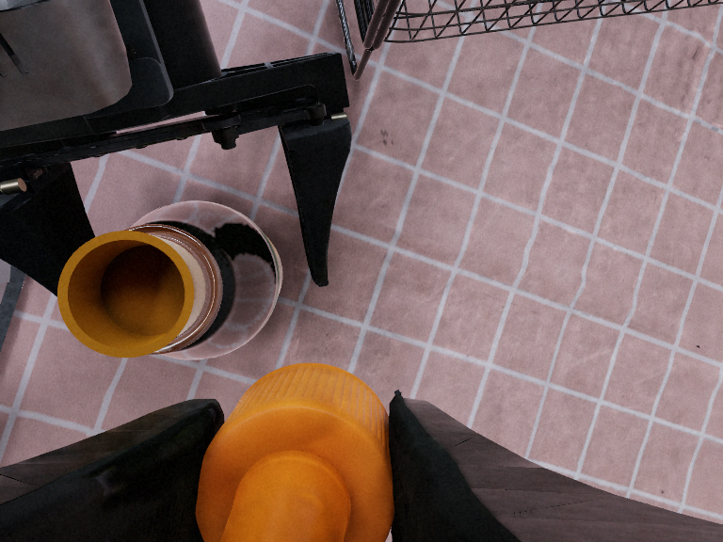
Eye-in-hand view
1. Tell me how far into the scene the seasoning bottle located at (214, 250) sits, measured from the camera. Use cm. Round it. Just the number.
12
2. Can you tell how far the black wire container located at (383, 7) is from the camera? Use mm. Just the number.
170
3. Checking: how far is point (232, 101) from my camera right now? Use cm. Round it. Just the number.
15
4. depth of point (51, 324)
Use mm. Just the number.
223
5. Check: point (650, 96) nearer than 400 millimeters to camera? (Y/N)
Y
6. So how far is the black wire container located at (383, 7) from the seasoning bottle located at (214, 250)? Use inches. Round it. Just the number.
5
